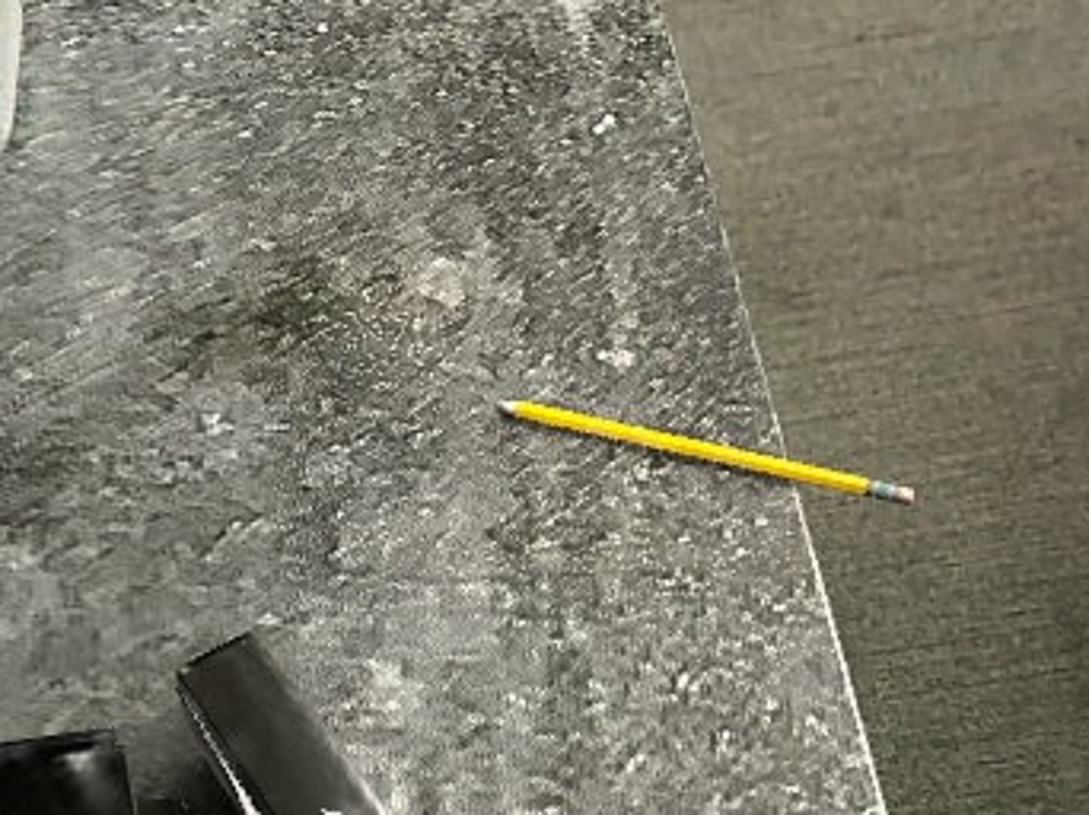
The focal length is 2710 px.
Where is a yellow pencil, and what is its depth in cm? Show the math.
Pixel: (902, 491)
Endpoints: (494, 403), (913, 498)
Size in the image = √((913 − 494)² + (498 − 403)²) = 430 px
Real size ≈ 18.7 cm
Depth = focal length × real size ÷ size in the image = 2710 × 18.7 ÷ 430 = 117.9 cm
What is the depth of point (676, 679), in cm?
112.3
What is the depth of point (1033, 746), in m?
2.060
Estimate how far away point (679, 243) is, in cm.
125.7
